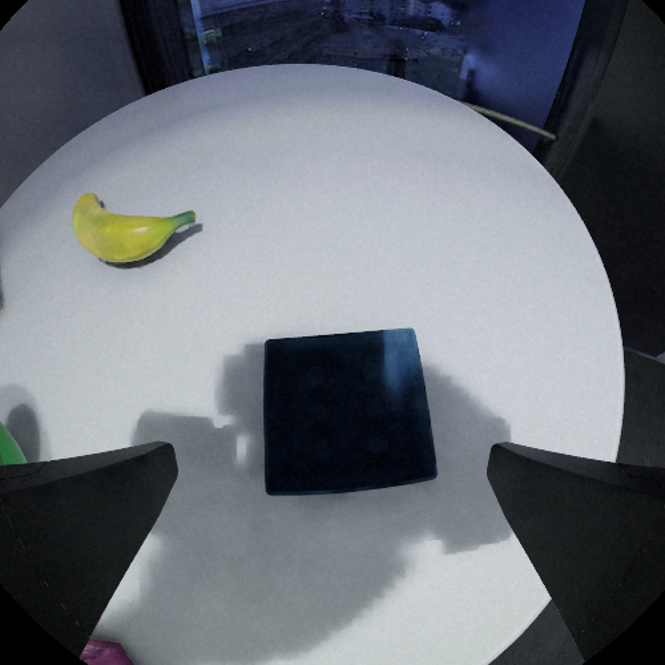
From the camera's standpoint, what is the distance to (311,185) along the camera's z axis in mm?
223

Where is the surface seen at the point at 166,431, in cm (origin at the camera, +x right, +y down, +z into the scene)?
(-9.0, 5.6, 14.1)

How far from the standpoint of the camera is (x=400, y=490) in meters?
0.129

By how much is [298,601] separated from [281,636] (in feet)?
0.085

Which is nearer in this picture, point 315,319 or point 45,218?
point 315,319

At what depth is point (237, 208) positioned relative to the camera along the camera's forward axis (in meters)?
0.213

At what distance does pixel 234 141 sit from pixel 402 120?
0.642 ft

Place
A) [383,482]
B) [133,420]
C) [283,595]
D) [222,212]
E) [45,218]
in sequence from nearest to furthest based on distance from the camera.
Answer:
[383,482] → [283,595] → [133,420] → [222,212] → [45,218]

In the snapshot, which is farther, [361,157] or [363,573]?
[361,157]

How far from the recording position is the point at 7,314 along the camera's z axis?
0.175m

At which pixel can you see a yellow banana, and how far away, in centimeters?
[111, 236], 16.2 centimeters

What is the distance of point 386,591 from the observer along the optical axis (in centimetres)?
10.6

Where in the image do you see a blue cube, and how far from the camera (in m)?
(365, 434), 0.093 m

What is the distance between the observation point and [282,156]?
24.6 centimetres

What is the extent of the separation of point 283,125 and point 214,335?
259 millimetres

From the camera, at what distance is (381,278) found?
182 millimetres

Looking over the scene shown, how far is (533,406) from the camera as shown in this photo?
0.143m

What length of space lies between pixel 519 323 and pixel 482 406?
63 mm

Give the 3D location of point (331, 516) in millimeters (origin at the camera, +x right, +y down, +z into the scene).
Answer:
(0, 88, 125)
